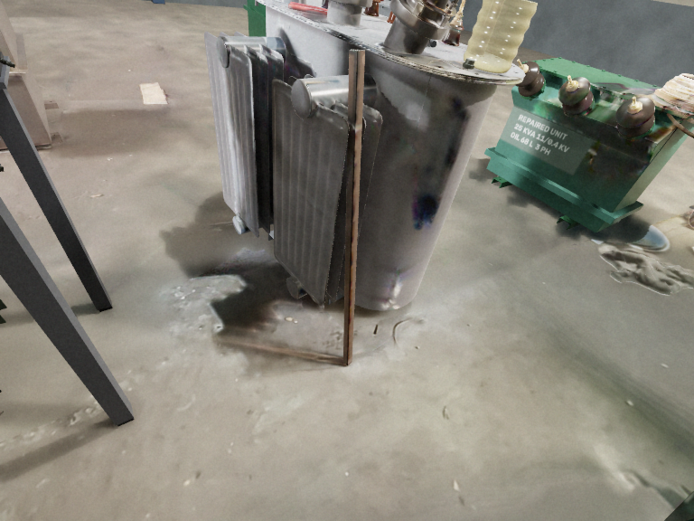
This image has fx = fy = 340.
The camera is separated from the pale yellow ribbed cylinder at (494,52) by 29.8 inches.
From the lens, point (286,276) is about 58.1 inches away.
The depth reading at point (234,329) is 48.8 inches.
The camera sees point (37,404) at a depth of 38.2 inches.
